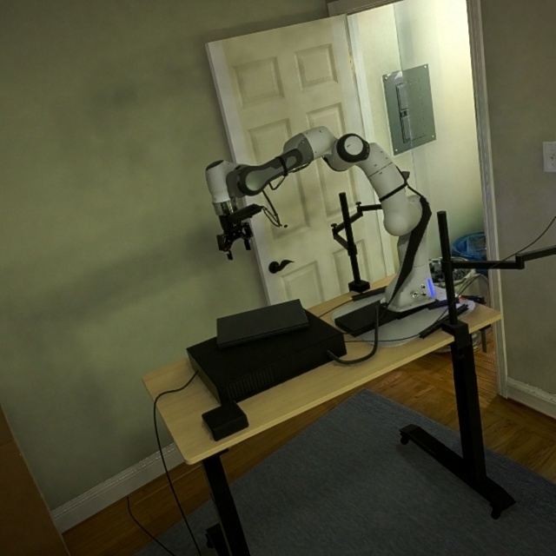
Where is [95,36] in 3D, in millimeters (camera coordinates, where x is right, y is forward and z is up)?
(-783, 2436, 1037)

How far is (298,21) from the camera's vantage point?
296.4 cm

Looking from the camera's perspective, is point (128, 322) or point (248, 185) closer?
point (248, 185)

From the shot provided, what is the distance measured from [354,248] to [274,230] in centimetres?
67.7

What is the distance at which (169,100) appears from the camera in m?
2.670

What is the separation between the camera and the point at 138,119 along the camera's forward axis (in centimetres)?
260.7

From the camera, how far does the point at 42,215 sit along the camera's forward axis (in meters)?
2.459

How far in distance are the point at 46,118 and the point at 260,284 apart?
53.75 inches

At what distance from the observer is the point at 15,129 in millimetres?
2336

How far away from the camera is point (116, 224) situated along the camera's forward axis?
2648mm

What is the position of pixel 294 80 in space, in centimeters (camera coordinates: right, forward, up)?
(8.1, 286.2, 99.9)

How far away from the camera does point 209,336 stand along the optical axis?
3.046 meters

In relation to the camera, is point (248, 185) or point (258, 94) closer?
point (248, 185)

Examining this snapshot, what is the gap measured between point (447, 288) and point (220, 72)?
149.0 centimetres

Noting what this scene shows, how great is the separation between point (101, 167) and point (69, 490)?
1.574 m

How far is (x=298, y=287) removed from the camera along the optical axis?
3.146 m

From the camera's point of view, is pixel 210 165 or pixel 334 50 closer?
pixel 210 165

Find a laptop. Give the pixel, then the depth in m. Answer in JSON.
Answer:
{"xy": [249, 330], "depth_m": 2.089}
